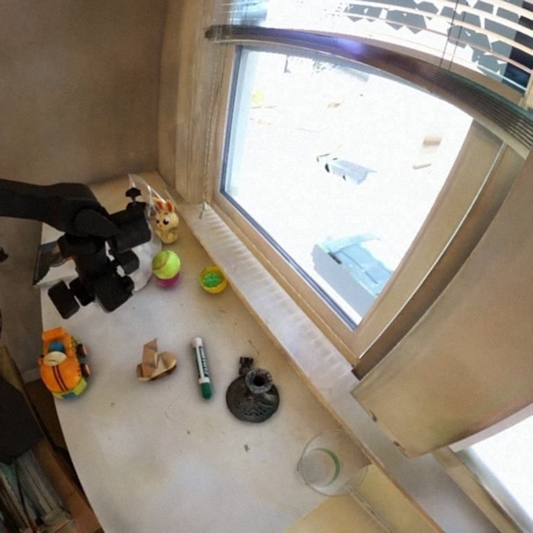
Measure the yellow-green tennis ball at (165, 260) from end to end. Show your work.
Real size ~ 5.9 cm
Edges: (165, 250), (165, 278)
Apparent size = 278 - 250 = 28 px
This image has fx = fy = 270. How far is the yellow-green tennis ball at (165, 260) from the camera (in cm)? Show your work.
Depth = focal length * real size / apparent size = 270 * 5.9 / 28 = 56.9 cm
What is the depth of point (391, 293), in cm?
33.2
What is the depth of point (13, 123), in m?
0.52
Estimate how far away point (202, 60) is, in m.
0.46
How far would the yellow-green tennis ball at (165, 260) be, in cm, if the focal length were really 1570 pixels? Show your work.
Depth = focal length * real size / apparent size = 1570 * 5.9 / 28 = 330.8 cm
